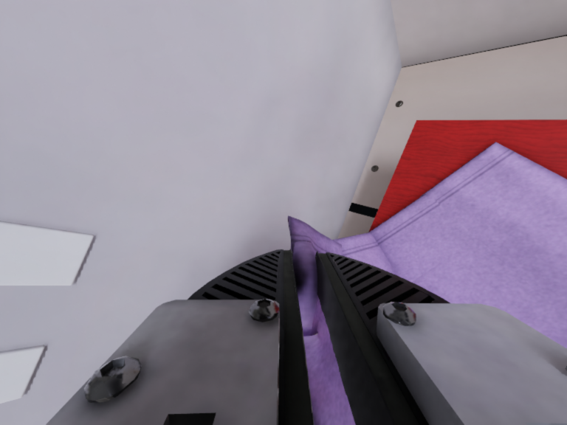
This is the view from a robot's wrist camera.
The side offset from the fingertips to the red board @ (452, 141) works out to 19 centimeters right.
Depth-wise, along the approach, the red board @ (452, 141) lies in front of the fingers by 14 centimeters.
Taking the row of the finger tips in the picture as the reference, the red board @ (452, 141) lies above it.
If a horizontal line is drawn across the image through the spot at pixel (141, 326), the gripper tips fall above it.
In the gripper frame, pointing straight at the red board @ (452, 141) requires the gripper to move up.
